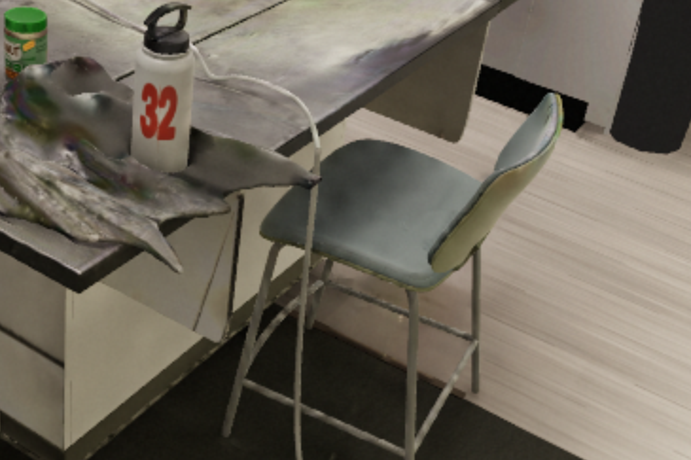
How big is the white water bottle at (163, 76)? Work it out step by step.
True span ≈ 27.3 cm
Opposite edges: (159, 172), (167, 3)
Apparent span = √((167 - 159)² + (172 - 3)²) = 169 px
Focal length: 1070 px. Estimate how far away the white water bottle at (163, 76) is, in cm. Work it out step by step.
Distance = focal length · true span / apparent span = 1070 · 27.3 / 169 = 172.8 cm
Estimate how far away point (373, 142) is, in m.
2.583
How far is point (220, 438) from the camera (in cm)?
254.6
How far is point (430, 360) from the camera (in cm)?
288.5
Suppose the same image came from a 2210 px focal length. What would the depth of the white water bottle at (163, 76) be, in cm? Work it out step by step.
Distance = focal length · true span / apparent span = 2210 · 27.3 / 169 = 357.0 cm
